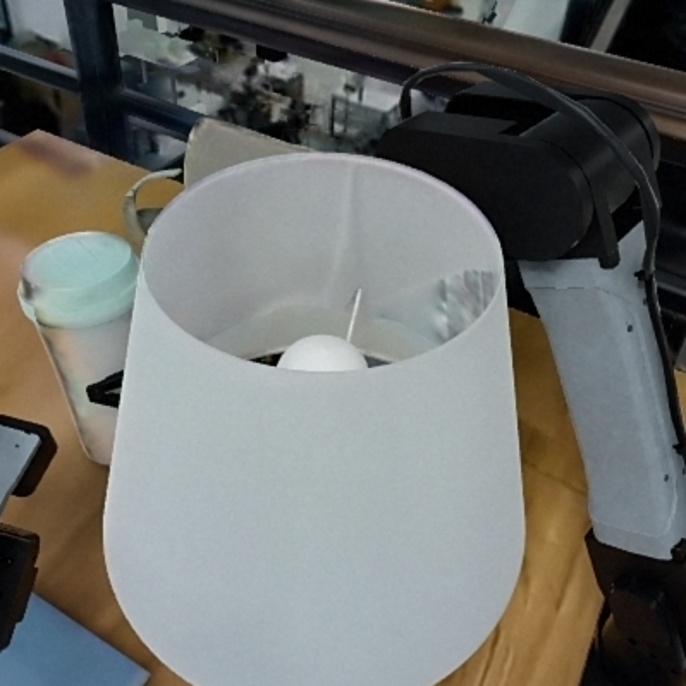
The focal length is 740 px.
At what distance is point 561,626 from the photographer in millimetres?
573

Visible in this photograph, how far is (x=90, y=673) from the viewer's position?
52.2cm

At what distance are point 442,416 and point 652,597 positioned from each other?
0.27m

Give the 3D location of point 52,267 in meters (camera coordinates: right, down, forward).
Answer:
(-0.215, -0.056, 0.541)

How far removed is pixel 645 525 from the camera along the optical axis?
43.9cm

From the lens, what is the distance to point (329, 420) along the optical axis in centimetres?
25.0

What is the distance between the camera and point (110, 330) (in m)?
0.55

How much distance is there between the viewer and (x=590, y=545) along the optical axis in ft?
1.57

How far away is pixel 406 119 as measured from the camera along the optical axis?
40.7 centimetres

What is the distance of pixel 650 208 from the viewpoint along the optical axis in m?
0.32

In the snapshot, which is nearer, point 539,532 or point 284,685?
point 284,685

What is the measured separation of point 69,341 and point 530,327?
19.33 inches

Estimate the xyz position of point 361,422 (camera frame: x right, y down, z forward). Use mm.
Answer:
(6, 27, 253)

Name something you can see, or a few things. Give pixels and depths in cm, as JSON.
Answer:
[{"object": "table lamp", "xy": [385, 483], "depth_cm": 26.9}]

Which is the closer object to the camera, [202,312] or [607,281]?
[607,281]

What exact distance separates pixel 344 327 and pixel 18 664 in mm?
327

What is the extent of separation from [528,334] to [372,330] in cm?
39.4

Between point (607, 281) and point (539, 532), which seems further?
point (539, 532)
